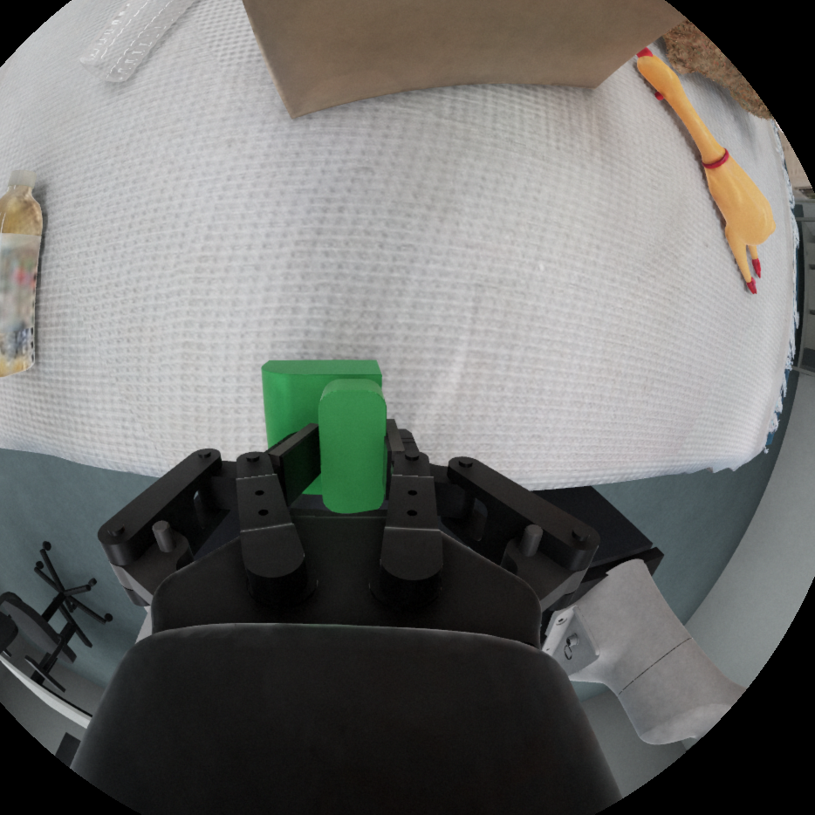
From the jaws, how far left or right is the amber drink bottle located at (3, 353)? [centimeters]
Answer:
31.4 centimeters to the left
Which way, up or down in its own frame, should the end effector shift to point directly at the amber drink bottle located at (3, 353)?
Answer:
up
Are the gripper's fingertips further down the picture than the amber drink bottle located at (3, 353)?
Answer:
yes
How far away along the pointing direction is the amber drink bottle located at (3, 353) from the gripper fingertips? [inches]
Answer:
1.6 inches
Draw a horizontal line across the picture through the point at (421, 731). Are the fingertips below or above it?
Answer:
above
